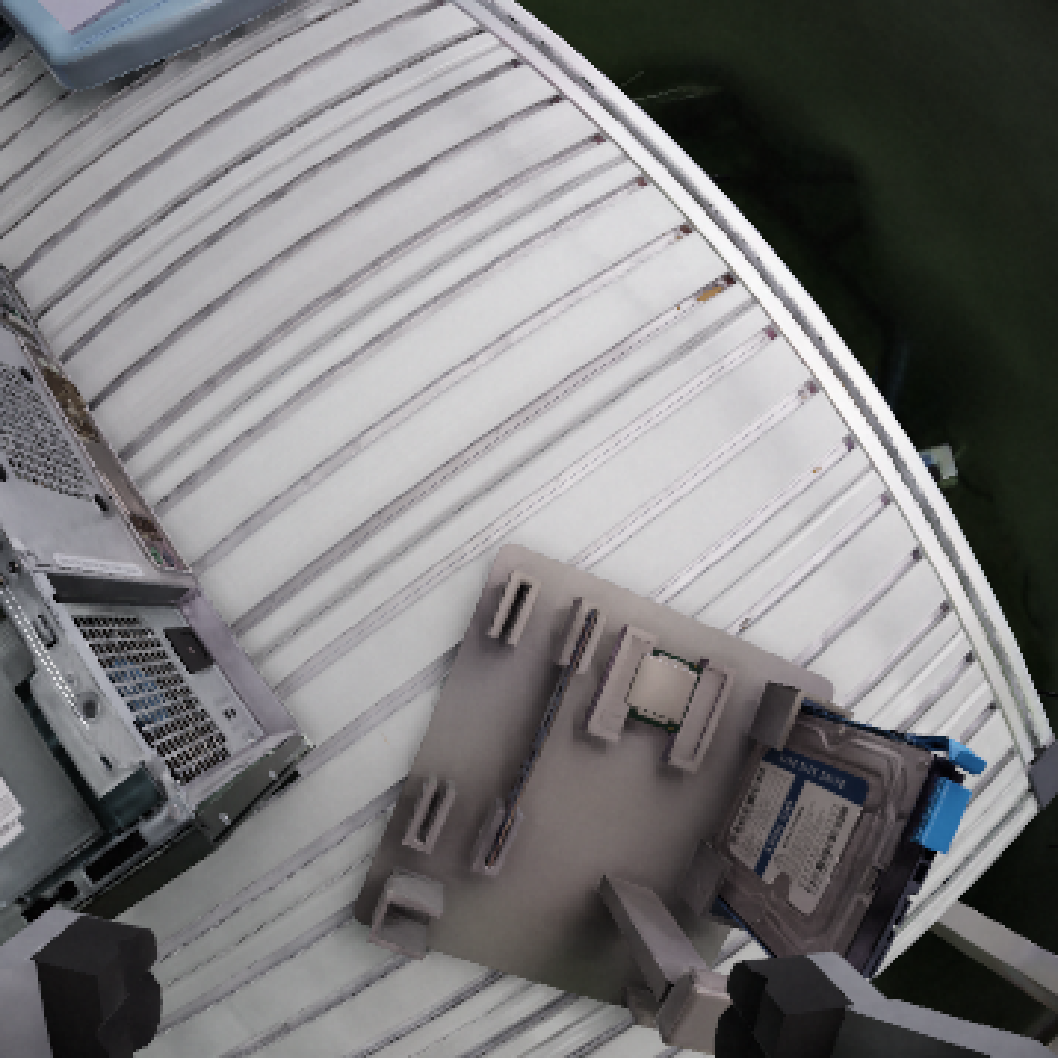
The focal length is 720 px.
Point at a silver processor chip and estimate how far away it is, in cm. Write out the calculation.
Pixel: (669, 698)
Endpoints: (648, 723), (675, 656)
Size in the image = √((675 - 648)² + (723 - 656)²) = 72 px
Physical size ≈ 3.7 cm
Distance from the camera = focal length · physical size / size in the image = 720 · 3.7 / 72 = 37.0 cm
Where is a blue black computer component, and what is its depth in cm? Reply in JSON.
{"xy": [828, 831], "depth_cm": 25.6}
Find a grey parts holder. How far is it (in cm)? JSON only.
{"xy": [630, 882], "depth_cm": 36.3}
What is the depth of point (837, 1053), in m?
0.064
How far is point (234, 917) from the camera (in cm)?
37.4
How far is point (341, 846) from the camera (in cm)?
37.2
